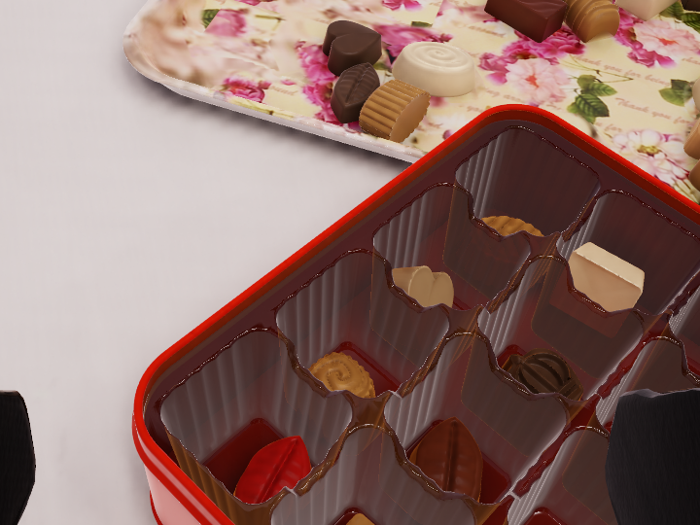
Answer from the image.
far object the small fluted caramel chocolate at (x=382, y=115) vs the spot at pixel (x=551, y=38) - the spot at pixel (x=551, y=38)
3D dist the spot at pixel (x=411, y=125) to the dark rectangular chocolate at (x=507, y=2) - 10.0 centimetres
distance the dark heart chocolate at (x=340, y=41) to the white swirl chocolate at (x=437, y=61) - 4.5 centimetres
viewer distance to the white swirl chocolate at (x=437, y=61) - 37.2 centimetres
greater camera distance (the dark rectangular chocolate at (x=507, y=2), the spot at pixel (x=615, y=262)) - the dark rectangular chocolate at (x=507, y=2)
nearer of the spot at pixel (x=14, y=107) and the spot at pixel (x=664, y=470) - the spot at pixel (x=664, y=470)
